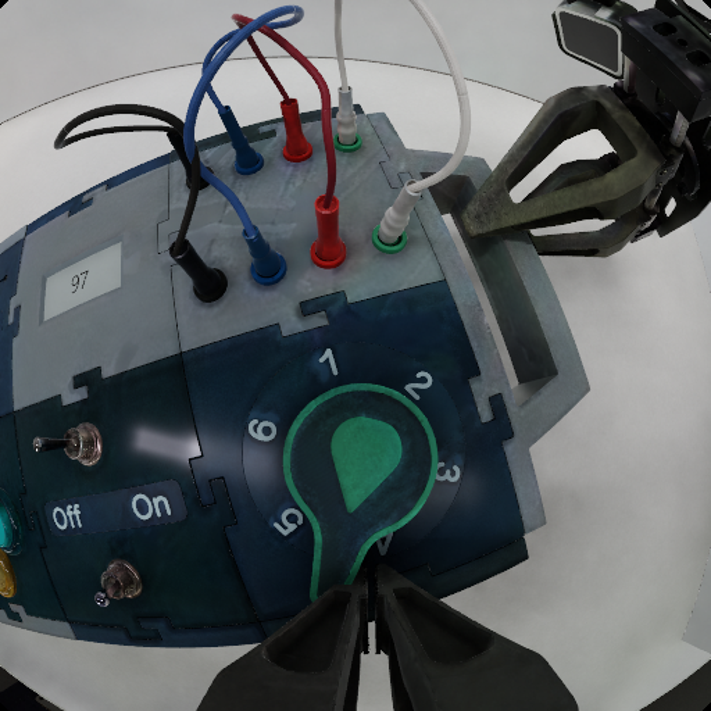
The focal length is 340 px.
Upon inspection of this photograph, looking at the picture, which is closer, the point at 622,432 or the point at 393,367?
the point at 393,367

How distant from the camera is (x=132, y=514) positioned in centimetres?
9.7

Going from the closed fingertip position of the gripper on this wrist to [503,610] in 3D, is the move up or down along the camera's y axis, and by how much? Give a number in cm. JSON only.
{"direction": "down", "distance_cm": 9.1}

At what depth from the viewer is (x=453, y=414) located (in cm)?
11.1

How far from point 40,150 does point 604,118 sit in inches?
20.75

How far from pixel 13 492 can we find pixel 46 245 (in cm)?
12.4

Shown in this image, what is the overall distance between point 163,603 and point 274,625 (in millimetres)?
43

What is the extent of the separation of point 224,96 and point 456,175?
266 millimetres

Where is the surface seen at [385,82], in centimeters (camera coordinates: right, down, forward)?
(2.9, -26.6, 25.9)

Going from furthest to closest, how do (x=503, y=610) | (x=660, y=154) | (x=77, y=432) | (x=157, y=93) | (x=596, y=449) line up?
(x=157, y=93) > (x=596, y=449) > (x=503, y=610) > (x=77, y=432) > (x=660, y=154)

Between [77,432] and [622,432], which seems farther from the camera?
[622,432]

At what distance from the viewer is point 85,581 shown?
8.7cm

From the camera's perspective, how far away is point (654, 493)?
0.18 metres

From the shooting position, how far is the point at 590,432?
0.19 meters

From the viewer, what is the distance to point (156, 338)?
11.2 cm

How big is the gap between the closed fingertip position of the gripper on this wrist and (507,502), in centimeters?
5.6

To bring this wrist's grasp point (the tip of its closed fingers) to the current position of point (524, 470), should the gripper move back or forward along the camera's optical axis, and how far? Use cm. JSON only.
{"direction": "forward", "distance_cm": 2.1}

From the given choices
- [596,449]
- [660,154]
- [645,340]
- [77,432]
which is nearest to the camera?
[660,154]

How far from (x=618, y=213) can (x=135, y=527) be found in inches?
8.21

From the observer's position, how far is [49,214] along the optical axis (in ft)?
0.41

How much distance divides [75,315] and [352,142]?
0.471 ft

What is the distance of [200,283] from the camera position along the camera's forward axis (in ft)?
0.35

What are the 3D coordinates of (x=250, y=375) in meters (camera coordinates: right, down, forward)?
(-0.035, 0.007, 0.111)

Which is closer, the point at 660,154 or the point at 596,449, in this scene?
the point at 660,154

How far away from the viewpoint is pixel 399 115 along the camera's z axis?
24.6cm

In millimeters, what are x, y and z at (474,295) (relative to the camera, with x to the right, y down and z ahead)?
(44, -23, 121)

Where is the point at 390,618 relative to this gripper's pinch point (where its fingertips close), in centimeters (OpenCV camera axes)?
(0.3, -1.4, -2.6)
